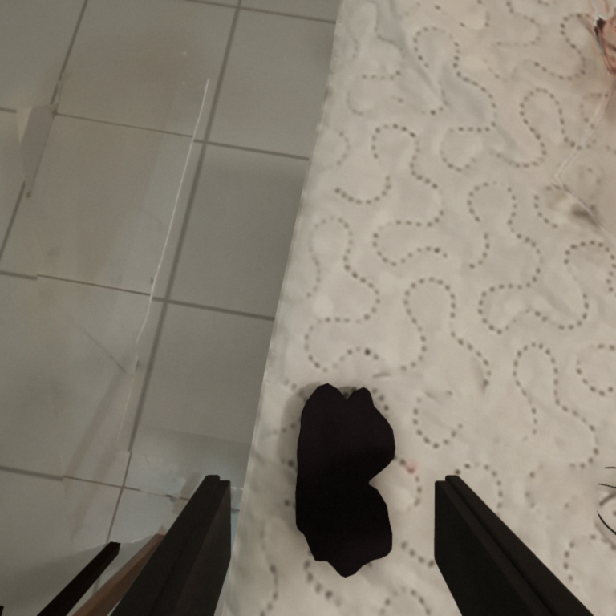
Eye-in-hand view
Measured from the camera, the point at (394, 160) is 108mm away.
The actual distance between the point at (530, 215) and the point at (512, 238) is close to 13mm.
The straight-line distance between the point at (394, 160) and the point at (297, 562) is 161mm.
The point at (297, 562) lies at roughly 89mm from the camera.
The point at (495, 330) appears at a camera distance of 99mm.
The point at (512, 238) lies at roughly 102mm from the camera.
